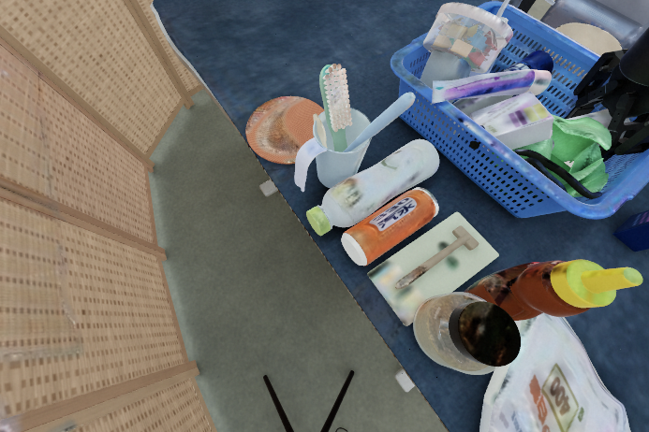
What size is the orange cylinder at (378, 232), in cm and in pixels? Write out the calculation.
Actual span ≈ 14.6 cm
Edge pixels: (347, 254), (434, 196)
Span in the image = √((434 − 347)² + (254 − 196)²) = 105 px
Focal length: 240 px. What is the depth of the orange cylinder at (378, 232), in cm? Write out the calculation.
Depth = focal length × actual span / span in the image = 240 × 14.6 / 105 = 33.4 cm
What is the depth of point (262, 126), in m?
0.442
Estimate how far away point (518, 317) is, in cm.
26.4
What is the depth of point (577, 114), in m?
0.375
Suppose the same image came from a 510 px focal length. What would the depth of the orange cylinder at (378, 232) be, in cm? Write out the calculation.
Depth = focal length × actual span / span in the image = 510 × 14.6 / 105 = 70.9 cm
